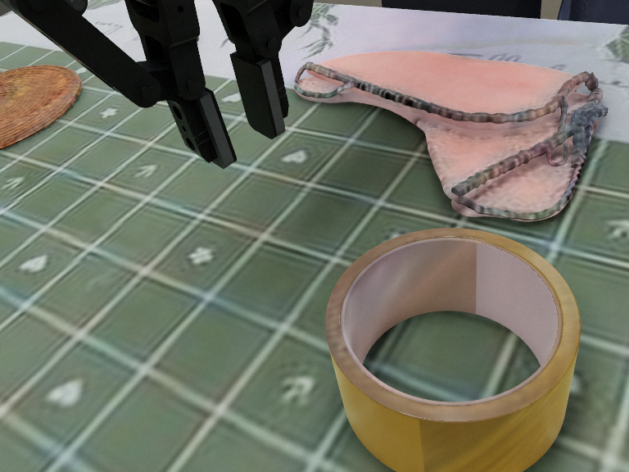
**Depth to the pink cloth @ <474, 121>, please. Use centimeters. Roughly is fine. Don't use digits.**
thirty-six centimetres

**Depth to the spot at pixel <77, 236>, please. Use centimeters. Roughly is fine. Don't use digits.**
thirty-seven centimetres

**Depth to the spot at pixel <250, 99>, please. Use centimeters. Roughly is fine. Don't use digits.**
twenty-seven centimetres

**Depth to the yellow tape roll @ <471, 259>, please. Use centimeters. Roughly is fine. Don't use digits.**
twenty-five centimetres

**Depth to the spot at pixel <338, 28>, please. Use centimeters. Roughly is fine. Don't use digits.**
fifty-three centimetres

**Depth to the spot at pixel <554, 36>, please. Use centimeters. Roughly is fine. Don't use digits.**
forty-five centimetres

